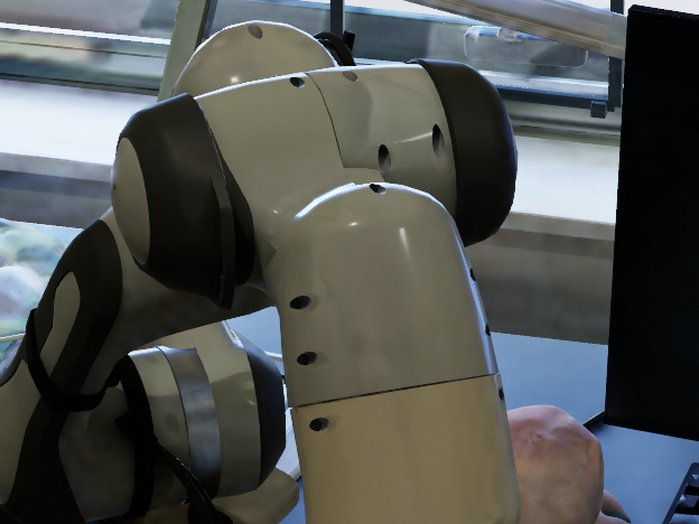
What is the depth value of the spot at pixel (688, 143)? 3.62 m
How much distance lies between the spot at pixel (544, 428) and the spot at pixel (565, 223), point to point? 0.44 m
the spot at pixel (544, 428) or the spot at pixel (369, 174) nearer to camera the spot at pixel (369, 174)
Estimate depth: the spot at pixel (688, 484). 3.75 m
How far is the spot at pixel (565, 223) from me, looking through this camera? 4.11 m
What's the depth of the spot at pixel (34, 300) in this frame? 3.98 m
